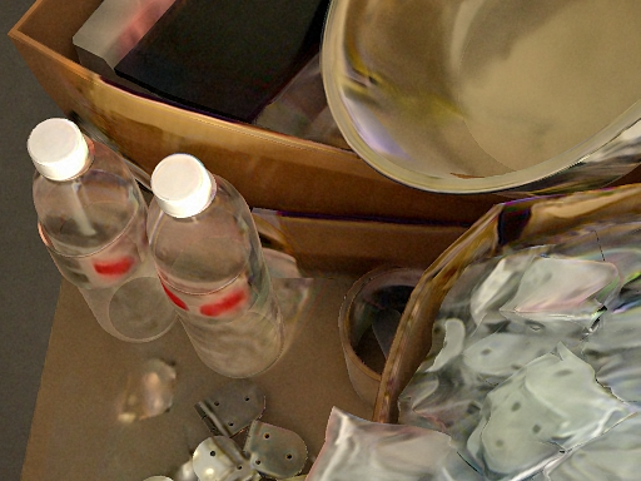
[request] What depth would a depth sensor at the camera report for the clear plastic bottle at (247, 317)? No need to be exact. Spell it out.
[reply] Forty-five inches.
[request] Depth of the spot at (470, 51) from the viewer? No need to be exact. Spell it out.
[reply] Forty-four inches.
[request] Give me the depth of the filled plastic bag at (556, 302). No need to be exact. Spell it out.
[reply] Thirty-seven inches.
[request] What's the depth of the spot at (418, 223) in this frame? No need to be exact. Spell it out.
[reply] Forty-four inches.
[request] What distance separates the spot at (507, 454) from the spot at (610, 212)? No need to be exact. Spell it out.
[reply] Seven inches.
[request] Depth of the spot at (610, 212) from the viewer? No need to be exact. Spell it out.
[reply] Thirty-nine inches.
